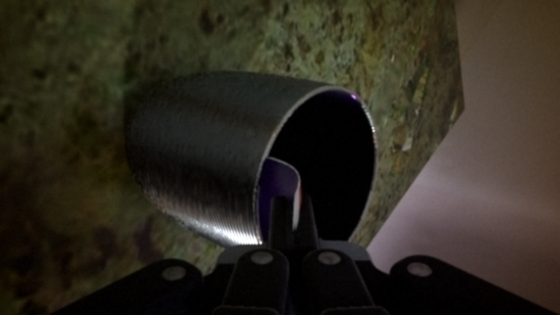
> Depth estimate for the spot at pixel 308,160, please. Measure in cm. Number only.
23.0
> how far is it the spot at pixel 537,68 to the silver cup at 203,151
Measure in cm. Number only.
166.3
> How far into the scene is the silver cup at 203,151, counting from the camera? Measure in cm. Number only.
16.3
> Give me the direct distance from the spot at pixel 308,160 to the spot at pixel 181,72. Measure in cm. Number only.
8.7
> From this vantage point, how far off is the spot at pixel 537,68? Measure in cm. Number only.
150.4
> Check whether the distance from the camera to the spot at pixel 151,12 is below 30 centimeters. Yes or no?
yes
